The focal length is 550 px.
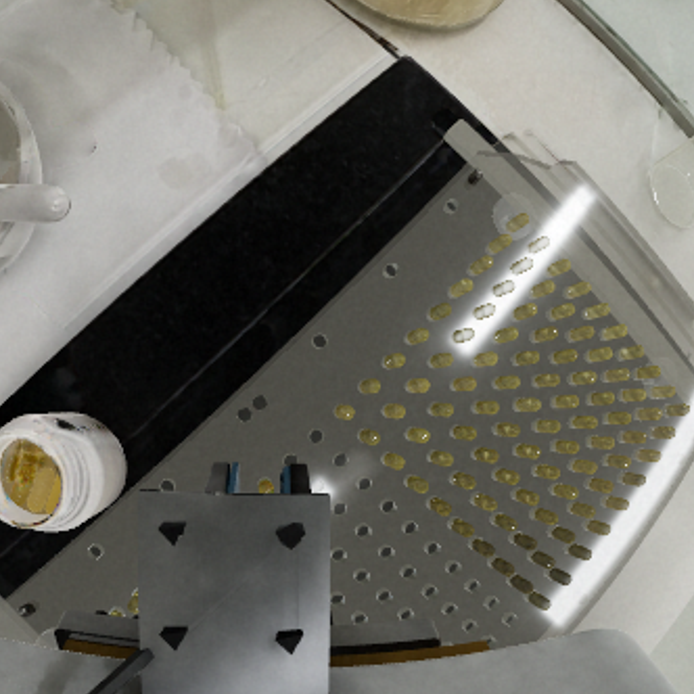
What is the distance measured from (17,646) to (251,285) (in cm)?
21.7

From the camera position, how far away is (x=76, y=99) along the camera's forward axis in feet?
0.919

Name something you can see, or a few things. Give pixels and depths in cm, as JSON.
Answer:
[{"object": "white pestle", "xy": [15, 201], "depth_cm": 18.5}, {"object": "small clear glass jar", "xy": [676, 189], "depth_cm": 32.5}, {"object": "open white bottle", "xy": [84, 437], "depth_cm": 20.7}]

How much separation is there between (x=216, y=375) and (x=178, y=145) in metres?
0.134

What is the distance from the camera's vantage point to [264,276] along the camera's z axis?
276 millimetres

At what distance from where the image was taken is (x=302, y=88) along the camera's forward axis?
309 millimetres

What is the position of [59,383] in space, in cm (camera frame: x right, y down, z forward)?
(-14.3, 2.2, 25.2)

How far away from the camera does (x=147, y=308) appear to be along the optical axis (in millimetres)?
264

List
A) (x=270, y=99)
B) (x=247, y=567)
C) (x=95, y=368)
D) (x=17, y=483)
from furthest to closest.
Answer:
1. (x=270, y=99)
2. (x=95, y=368)
3. (x=17, y=483)
4. (x=247, y=567)

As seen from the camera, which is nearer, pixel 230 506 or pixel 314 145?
pixel 230 506

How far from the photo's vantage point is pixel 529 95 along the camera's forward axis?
1.113 feet

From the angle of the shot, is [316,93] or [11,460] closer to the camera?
[11,460]

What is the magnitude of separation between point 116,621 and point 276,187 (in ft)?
0.768

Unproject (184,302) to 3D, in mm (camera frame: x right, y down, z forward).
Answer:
(-81, -22, 268)

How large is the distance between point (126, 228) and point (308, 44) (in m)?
0.164

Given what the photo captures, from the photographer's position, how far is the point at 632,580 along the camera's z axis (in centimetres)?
32.3

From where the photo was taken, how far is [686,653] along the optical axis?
1337 millimetres

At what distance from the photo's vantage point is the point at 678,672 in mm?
1328
